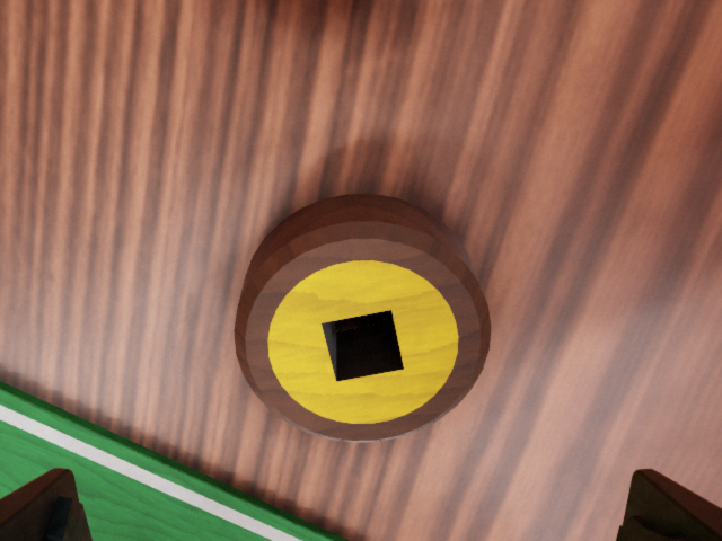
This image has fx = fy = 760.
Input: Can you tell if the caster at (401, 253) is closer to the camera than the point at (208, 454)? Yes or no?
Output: yes
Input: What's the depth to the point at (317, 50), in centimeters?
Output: 14.6
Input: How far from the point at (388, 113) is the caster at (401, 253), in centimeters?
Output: 3.0
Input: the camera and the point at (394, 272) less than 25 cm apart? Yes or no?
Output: yes
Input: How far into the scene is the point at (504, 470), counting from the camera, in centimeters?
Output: 19.3
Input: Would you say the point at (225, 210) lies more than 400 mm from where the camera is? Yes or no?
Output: no
